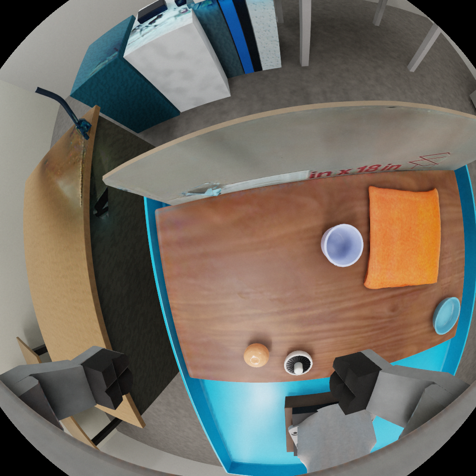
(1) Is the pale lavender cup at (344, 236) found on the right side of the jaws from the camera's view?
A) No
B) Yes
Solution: B
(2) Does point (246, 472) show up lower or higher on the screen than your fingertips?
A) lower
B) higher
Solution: A
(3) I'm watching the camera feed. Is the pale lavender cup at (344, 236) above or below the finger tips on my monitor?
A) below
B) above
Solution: B
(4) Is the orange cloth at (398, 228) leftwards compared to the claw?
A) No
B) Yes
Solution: A
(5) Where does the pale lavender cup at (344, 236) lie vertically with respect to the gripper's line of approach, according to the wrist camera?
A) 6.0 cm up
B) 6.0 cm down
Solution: A
